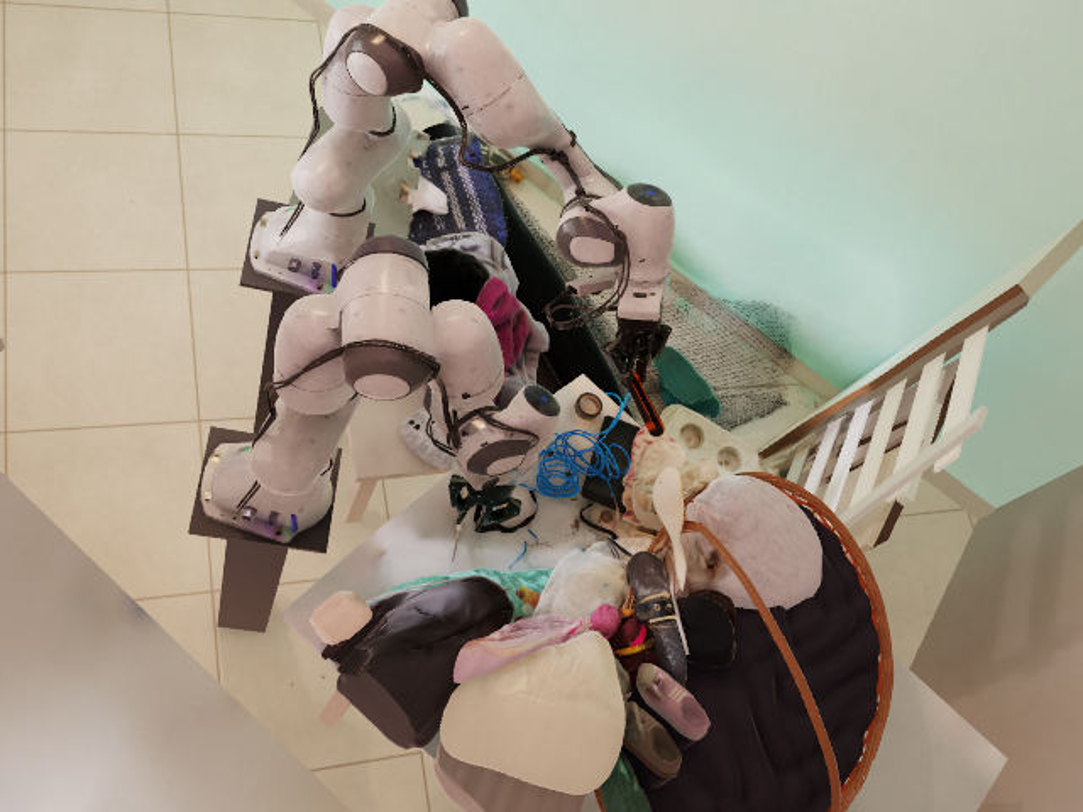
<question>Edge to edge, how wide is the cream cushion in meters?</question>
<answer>0.26 m</answer>
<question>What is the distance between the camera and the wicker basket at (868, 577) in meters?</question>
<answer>1.97 m</answer>
